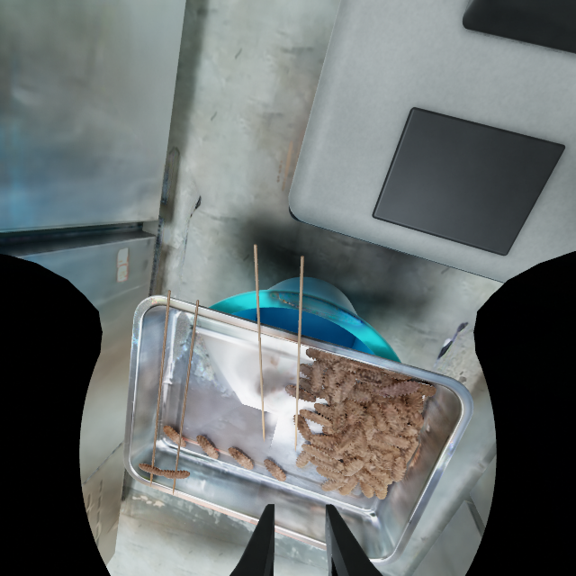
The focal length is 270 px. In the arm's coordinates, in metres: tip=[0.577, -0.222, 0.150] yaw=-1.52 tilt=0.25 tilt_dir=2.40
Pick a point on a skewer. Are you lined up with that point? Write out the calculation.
Skewer: pixel (167, 473)
Where the gripper would land: (325, 309)
Error right in the image ~ -0.204 m
Error up in the image ~ -0.231 m
Image right, in the arm's axes = (cos(yaw), sin(yaw)) = (cos(-1.52), sin(-1.52)) = (0.051, -0.999)
Image up, in the arm's axes = (-sin(yaw), cos(yaw)) = (0.999, 0.051)
Move = error right * image right + error up * image up = -0.204 * (0.051, -0.999) + (-0.231) * (0.999, 0.051) = (-0.241, 0.192) m
New position = tip + move = (0.577, -0.222) + (-0.241, 0.192) = (0.336, -0.030) m
Length of the move = sqrt((-0.241)**2 + 0.192**2) = 0.308 m
Lined up (within 0.02 m)? 0.308 >= 0.02, so no
